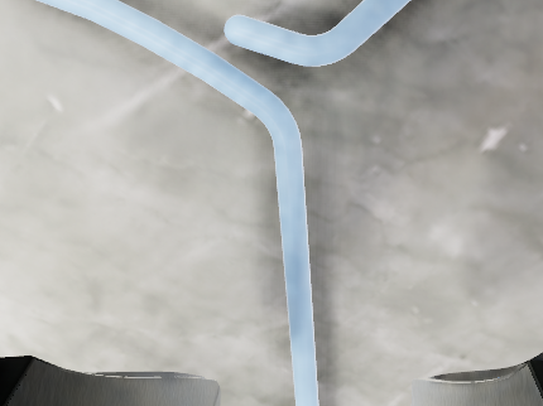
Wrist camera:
sideways and up-down fingertip shift to the surface at column 100, row 98:
3.2 centimeters left and 3.1 centimeters up.
fingertips to the surface at column 100, row 98 along approach axis:
2.7 centimeters.
